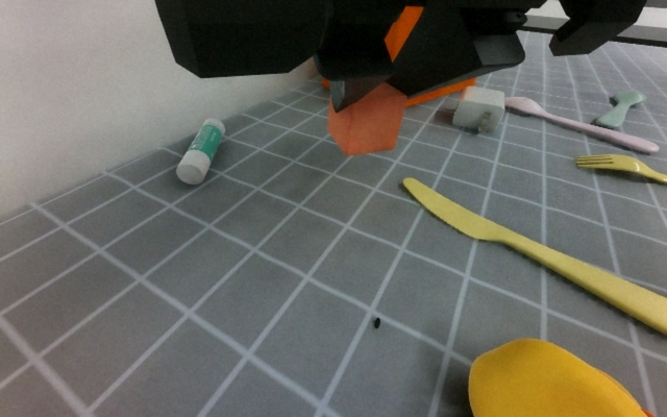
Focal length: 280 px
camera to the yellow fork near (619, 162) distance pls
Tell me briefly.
Approximately 23.9 cm.
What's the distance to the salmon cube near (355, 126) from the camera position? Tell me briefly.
The camera is 16.1 cm from the salmon cube near (355, 126).
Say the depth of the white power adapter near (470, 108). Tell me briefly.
29.4 cm, roughly.
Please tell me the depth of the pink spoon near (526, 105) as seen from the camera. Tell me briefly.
Somewhere near 33.4 cm.
